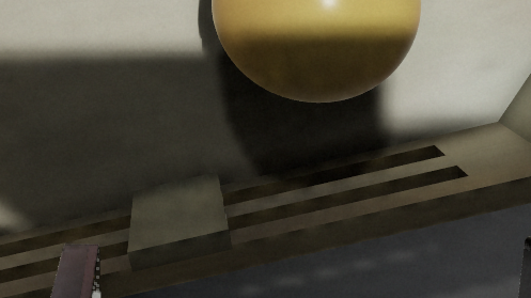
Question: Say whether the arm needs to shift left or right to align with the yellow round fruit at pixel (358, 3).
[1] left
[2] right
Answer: [2]

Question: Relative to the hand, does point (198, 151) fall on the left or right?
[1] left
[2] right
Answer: [1]

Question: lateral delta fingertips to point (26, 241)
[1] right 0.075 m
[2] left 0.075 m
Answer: [2]

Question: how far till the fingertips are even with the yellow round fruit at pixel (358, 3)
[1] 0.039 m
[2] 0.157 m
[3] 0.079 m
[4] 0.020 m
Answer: [1]

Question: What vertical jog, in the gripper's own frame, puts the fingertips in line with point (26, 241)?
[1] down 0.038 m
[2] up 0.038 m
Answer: [1]

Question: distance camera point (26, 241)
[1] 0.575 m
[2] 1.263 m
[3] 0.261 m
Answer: [3]

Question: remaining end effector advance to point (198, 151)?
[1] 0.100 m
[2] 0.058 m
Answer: [1]

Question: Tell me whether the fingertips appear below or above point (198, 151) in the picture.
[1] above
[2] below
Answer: [2]

